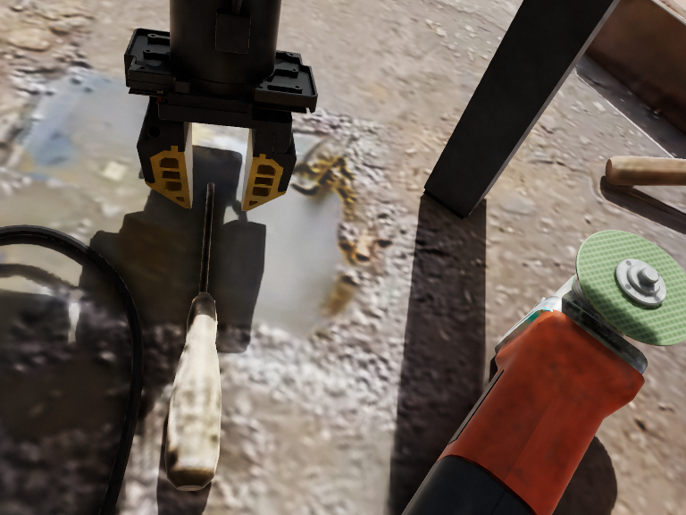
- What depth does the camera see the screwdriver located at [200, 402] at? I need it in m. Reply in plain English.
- It's roughly 0.275 metres from the lens.
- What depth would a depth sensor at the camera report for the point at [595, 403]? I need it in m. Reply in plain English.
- Depth: 0.286 metres.
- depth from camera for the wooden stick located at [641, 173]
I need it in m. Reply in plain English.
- 0.476 metres from the camera.
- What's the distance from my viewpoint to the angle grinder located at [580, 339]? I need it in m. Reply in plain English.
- Roughly 0.296 metres.
